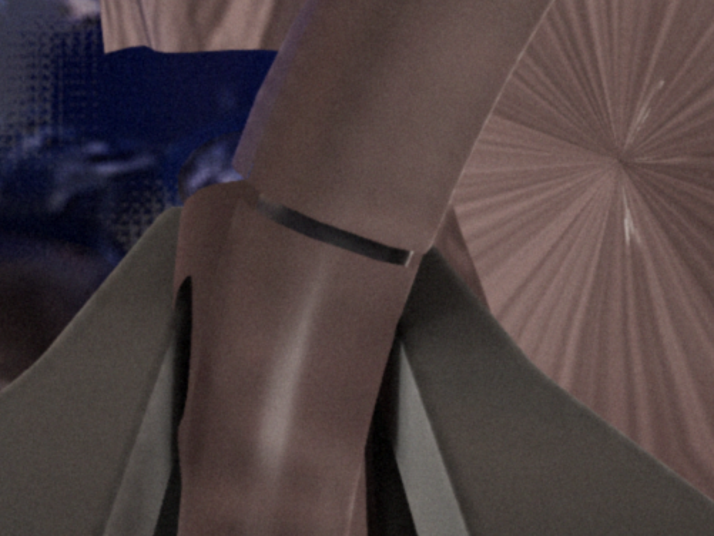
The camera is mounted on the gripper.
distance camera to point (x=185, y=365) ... 10.3cm
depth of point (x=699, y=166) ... 34.7cm
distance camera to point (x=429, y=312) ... 9.8cm
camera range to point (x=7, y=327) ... 33.2cm
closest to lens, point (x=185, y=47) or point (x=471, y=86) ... point (x=471, y=86)
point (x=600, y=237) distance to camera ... 34.8cm
